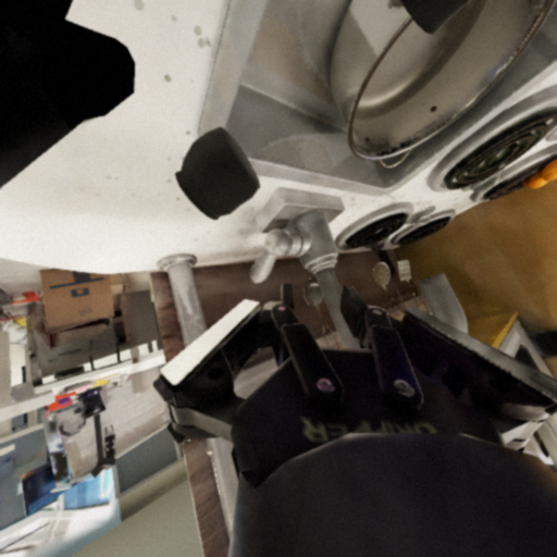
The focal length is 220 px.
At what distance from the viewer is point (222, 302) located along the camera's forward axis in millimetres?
298

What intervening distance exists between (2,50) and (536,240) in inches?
25.84

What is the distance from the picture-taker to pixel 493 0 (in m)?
0.157

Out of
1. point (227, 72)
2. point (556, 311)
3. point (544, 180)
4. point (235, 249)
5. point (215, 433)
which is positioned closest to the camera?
point (215, 433)

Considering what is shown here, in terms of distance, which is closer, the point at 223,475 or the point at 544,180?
the point at 223,475

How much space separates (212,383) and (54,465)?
1781 mm

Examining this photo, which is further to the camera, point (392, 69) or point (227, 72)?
point (392, 69)

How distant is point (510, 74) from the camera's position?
0.184m

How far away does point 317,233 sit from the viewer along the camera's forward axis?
0.215m

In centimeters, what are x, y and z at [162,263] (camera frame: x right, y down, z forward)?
(-13.3, -1.7, 25.1)

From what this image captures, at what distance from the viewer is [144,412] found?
5.207 ft

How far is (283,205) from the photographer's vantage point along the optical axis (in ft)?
0.649

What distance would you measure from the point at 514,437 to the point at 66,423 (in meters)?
1.837

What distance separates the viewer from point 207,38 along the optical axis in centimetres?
9.2

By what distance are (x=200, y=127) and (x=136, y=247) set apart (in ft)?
0.463

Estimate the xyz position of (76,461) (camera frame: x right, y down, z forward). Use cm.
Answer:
(-108.8, 98.8, 118.2)

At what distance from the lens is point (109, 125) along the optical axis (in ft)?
0.362
